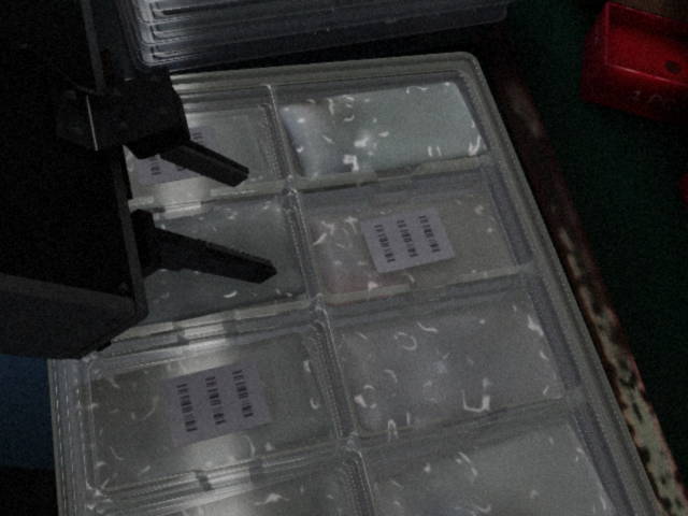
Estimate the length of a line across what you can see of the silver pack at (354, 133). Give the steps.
Real span ≈ 12.4 cm
Opposite edges: (290, 142), (472, 119)
Span in pixels = √((472 - 290)² + (142 - 119)²) = 183 px
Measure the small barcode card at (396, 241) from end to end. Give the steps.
Real span ≈ 5.2 cm
Opposite edges: (368, 248), (446, 231)
Span in pixels = √((446 - 368)² + (248 - 231)²) = 80 px
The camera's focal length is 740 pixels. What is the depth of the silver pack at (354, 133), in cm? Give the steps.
Distance from the camera = focal length × real span / span in pixels = 740 × 12.4 / 183 = 50.1 cm
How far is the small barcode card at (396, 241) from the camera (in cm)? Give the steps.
Distance from the camera = focal length × real span / span in pixels = 740 × 5.2 / 80 = 48.1 cm
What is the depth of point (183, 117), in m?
0.295
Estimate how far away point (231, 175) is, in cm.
39.7
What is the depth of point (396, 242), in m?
0.453
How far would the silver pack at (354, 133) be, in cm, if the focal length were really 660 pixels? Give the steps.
Distance from the camera = focal length × real span / span in pixels = 660 × 12.4 / 183 = 44.7 cm
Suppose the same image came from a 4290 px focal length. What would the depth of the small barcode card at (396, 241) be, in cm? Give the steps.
Distance from the camera = focal length × real span / span in pixels = 4290 × 5.2 / 80 = 278.9 cm
